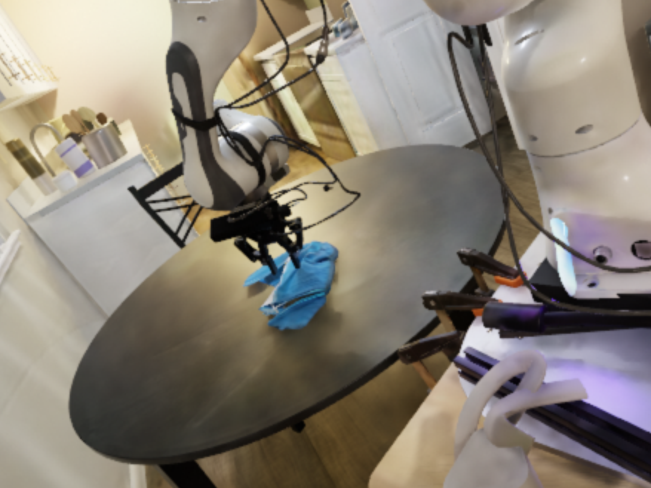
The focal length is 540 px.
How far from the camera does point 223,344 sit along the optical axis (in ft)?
3.527

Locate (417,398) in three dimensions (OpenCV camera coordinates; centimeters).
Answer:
(30.7, 51.3, 178.3)

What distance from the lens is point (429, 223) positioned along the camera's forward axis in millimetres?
1097

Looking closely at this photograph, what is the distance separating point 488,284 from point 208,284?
1.195 meters

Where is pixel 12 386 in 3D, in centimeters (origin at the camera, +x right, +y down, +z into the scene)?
(-89.8, 41.2, 165.1)

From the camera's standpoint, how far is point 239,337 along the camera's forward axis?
107.0cm

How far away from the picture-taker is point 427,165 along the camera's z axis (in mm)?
1357

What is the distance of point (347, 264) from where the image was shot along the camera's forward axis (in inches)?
43.77

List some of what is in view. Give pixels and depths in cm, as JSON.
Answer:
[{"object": "blue kitchen towel", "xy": [312, 255], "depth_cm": 112.6}, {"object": "black chair", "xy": [151, 187], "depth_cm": 222.4}]

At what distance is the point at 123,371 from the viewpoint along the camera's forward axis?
1179 mm

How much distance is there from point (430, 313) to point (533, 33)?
1.565 feet

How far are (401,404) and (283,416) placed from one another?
1.074 metres

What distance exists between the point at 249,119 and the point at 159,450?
544 millimetres

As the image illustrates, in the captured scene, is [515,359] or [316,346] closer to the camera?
[515,359]

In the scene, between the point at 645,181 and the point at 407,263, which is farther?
the point at 407,263

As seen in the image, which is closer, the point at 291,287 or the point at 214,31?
the point at 214,31

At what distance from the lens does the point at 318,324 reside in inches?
38.43

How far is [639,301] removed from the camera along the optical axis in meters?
0.485
